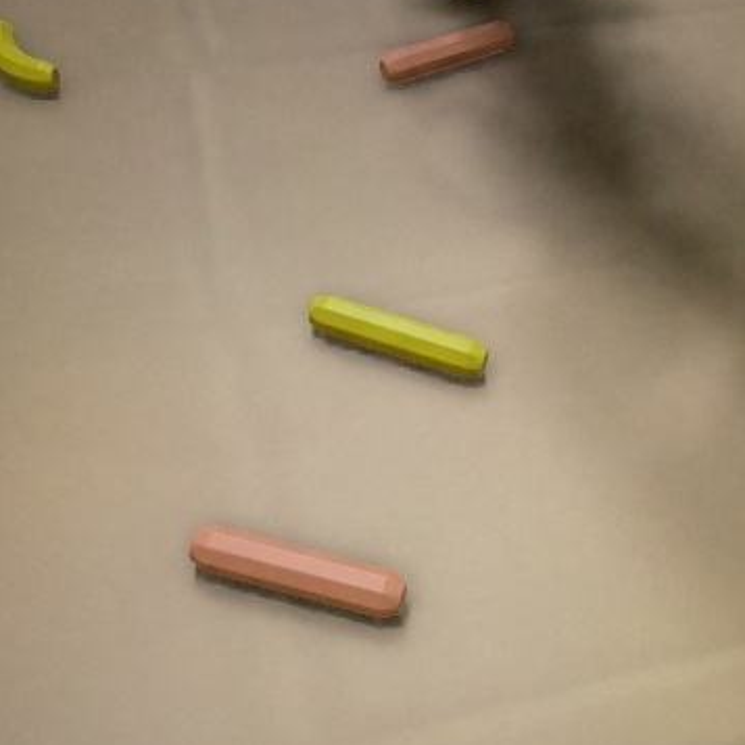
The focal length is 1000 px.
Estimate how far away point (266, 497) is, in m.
0.417
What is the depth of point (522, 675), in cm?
37.7
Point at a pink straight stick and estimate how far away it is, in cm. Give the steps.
Pixel: (472, 49)
Endpoints: (379, 72), (512, 31)
Span in the image = √((512 - 379)² + (72 - 31)²) = 139 px
Actual span ≈ 8.6 cm
Distance = focal length · actual span / span in the image = 1000 · 8.6 / 139 = 61.9 cm
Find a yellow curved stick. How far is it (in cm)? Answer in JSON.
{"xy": [17, 67], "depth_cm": 55.4}
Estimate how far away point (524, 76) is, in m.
0.597
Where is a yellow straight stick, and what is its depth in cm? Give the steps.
Pixel: (362, 328)
Endpoints: (310, 308), (485, 364)
Span in the image = √((485 - 310)² + (364 - 308)²) = 184 px
Actual span ≈ 8.5 cm
Distance = focal length · actual span / span in the image = 1000 · 8.5 / 184 = 46.2 cm
